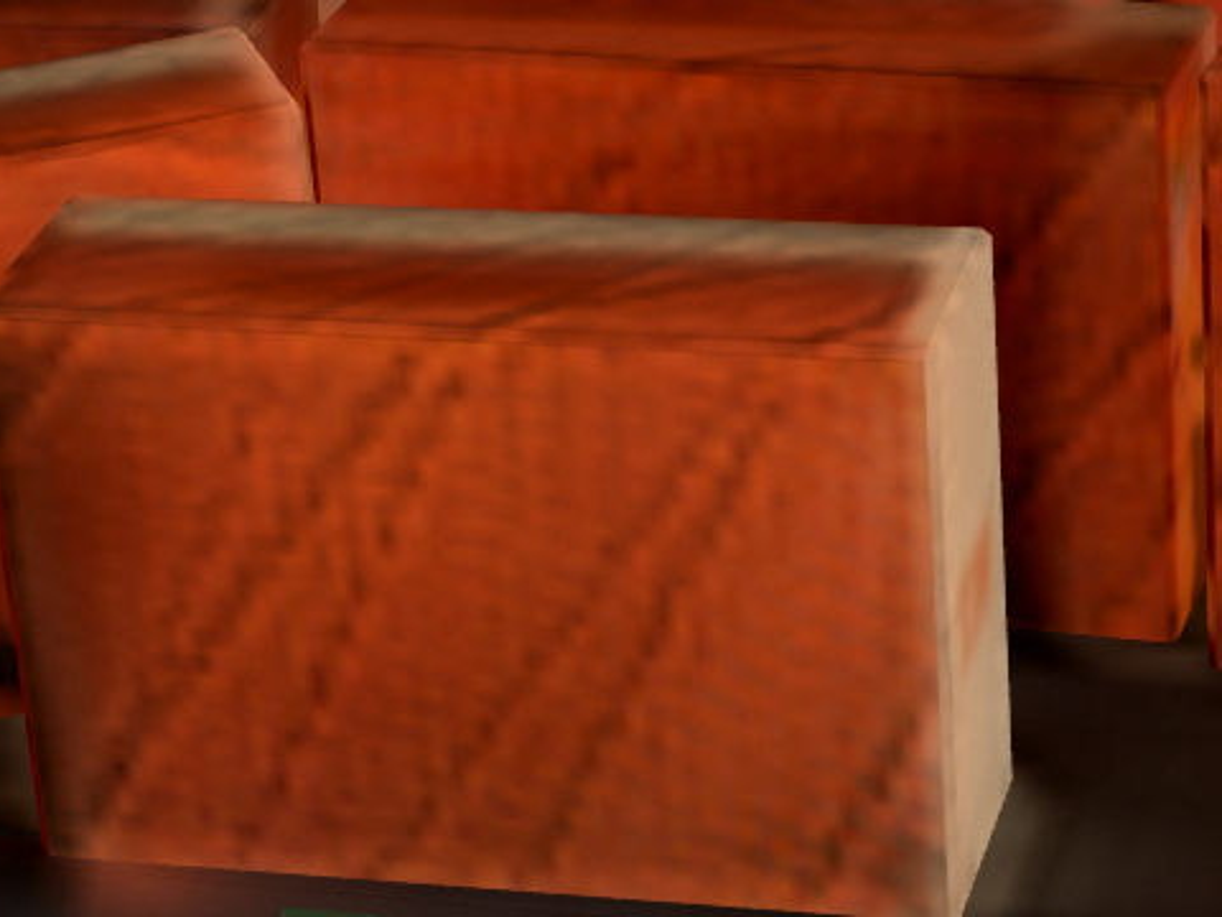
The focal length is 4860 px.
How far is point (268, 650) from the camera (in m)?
0.568
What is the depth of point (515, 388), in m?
0.543
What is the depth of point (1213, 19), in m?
0.603
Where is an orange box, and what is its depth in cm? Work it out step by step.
Pixel: (502, 523)
Edge pixels: (0, 536), (1005, 575)
Size in the image = √((1005 - 0)² + (575 - 536)²) = 1006 px
Physical size ≈ 11.7 cm
Distance = focal length × physical size / size in the image = 4860 × 11.7 / 1006 = 56.5 cm
